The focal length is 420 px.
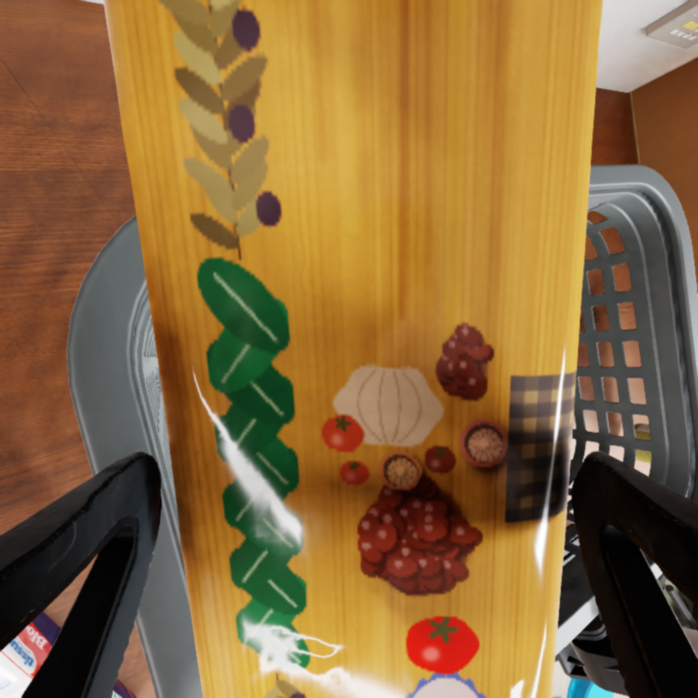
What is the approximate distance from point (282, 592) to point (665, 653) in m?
0.07

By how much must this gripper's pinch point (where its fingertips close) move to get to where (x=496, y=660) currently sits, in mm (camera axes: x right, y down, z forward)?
(29, 41, 1)

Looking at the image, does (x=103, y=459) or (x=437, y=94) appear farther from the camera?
(x=103, y=459)

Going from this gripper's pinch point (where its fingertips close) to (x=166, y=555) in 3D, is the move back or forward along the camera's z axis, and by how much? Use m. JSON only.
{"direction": "forward", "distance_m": 0.057}

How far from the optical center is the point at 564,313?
0.262ft

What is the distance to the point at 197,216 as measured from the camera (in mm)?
70

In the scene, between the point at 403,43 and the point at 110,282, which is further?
the point at 110,282

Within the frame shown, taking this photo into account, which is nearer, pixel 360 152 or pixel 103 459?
pixel 360 152

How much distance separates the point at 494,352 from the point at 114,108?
1.482 ft

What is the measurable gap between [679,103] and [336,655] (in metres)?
1.03

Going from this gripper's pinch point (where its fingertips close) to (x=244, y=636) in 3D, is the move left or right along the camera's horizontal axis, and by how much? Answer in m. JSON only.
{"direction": "left", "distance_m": 0.026}

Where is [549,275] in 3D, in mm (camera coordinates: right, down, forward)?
(37, -13, 77)

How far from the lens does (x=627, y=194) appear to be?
12.45 inches

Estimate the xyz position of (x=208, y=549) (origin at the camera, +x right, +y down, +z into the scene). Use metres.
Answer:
(-0.028, 0.040, 0.084)

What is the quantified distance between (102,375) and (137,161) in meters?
0.09

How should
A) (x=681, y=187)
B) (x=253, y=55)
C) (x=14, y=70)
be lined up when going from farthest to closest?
(x=681, y=187)
(x=14, y=70)
(x=253, y=55)

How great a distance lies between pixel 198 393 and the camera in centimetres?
7.6

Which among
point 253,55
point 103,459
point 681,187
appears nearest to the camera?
point 253,55

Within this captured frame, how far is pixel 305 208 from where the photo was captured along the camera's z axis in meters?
0.07

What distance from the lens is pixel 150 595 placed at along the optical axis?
14.6 centimetres

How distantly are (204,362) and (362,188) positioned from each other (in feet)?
0.14

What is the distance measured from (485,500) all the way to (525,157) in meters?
0.06

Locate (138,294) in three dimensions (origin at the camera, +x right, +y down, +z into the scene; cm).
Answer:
(-7.3, -1.9, 14.4)

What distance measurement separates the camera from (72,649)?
0.231 feet

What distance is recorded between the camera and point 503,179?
0.236 ft

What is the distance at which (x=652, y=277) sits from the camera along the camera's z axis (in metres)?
0.36

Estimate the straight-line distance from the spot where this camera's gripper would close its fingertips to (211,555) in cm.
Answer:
3.5
